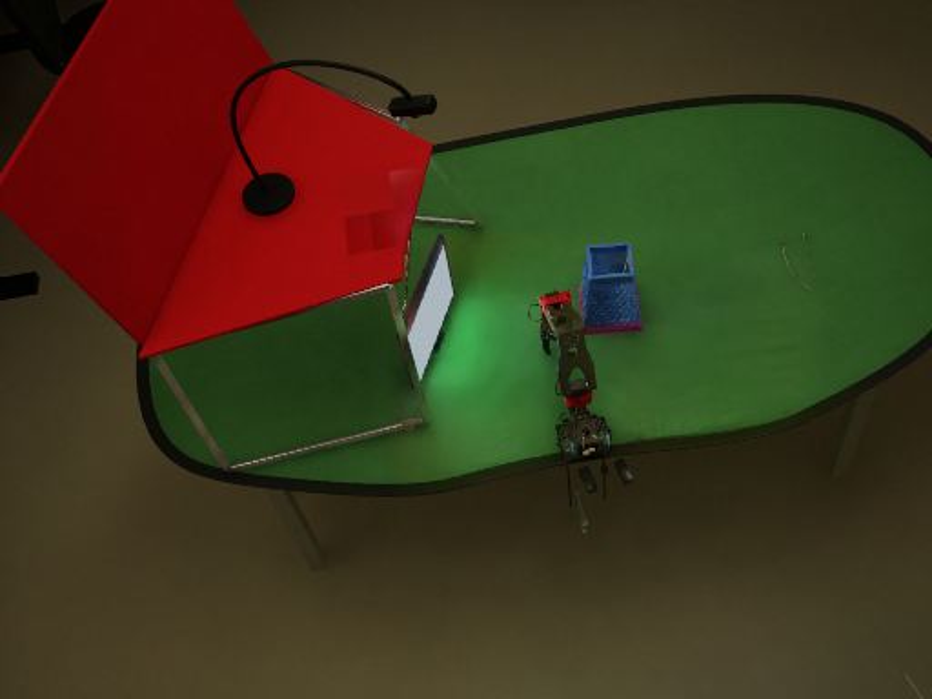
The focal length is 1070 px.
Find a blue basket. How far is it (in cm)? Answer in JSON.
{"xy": [616, 292], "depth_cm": 220.6}
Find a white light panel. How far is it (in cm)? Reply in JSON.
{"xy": [430, 306], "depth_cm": 223.8}
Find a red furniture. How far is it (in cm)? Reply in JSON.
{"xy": [199, 212], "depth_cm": 198.3}
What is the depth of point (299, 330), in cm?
239.1
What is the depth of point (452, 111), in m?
3.807
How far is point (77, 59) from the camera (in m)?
1.726
